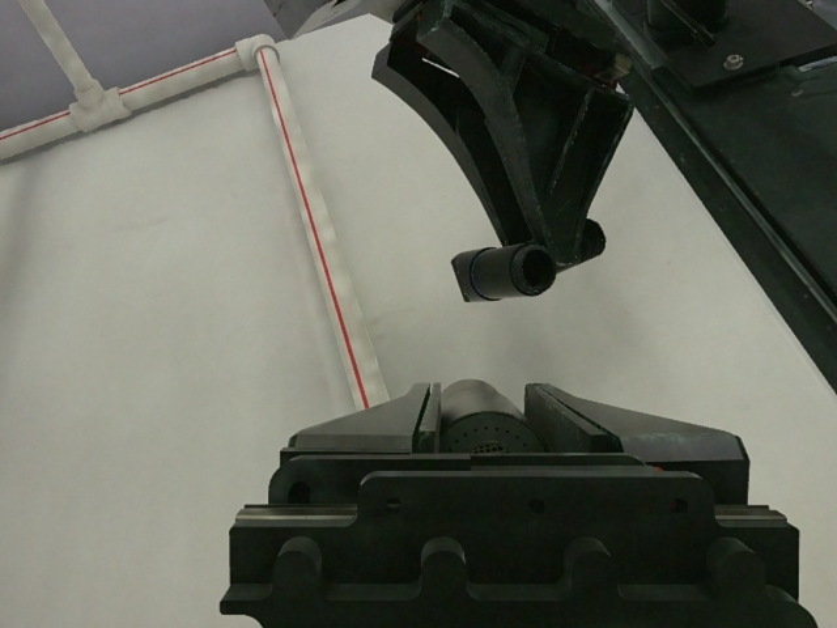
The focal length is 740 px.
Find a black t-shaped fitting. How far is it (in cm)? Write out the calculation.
Pixel: (500, 283)
Endpoints: (457, 285), (605, 245)
Span in pixels = √((605 - 457)² + (285 - 245)²) = 153 px
Actual span ≈ 7.5 cm
Depth = focal length × actual span / span in pixels = 740 × 7.5 / 153 = 36.3 cm
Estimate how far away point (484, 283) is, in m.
0.346
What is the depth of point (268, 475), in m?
0.442
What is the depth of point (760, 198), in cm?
49.3
